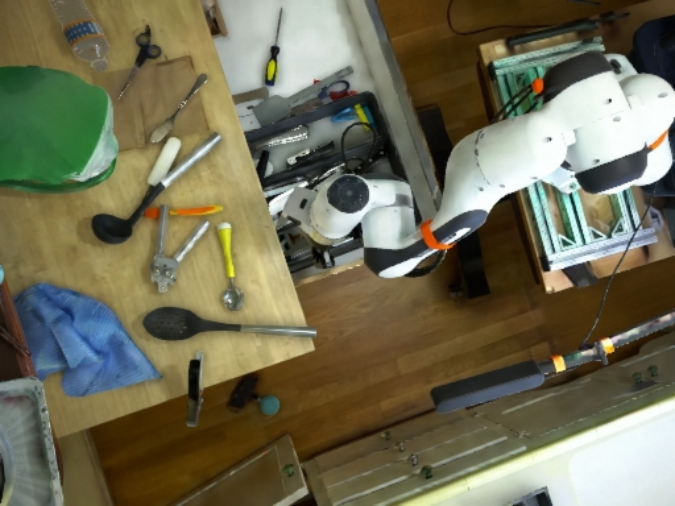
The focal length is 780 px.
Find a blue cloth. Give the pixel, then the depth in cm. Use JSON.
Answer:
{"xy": [63, 337], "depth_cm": 153.9}

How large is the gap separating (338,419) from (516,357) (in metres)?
0.628

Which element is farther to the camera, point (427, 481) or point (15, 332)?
point (427, 481)

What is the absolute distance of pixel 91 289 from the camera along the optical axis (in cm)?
160.0

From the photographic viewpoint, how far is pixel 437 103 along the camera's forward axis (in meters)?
2.637

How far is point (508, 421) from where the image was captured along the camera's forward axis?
83.00 inches

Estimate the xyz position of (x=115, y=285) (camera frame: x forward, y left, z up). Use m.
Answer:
(1.605, 0.457, -0.066)

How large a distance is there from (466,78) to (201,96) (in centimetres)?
126.7

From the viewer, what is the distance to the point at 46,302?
1.551 meters

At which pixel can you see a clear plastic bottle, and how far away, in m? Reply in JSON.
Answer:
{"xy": [78, 29], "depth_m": 1.565}

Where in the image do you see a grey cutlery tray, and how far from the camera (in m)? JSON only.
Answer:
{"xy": [313, 117], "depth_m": 1.846}

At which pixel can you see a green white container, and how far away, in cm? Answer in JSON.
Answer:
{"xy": [61, 117], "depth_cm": 138.8}

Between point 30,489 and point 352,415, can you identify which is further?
point 352,415

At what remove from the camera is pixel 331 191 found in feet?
4.330

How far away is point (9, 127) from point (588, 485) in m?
1.499

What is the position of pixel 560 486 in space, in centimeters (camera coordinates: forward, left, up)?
(169.2, -48.4, -50.7)

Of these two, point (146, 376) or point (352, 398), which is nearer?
point (146, 376)

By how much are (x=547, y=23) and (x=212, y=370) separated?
1.799 metres

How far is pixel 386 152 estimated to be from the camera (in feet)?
6.095

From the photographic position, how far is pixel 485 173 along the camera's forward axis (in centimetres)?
118.0

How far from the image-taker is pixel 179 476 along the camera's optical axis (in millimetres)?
2454
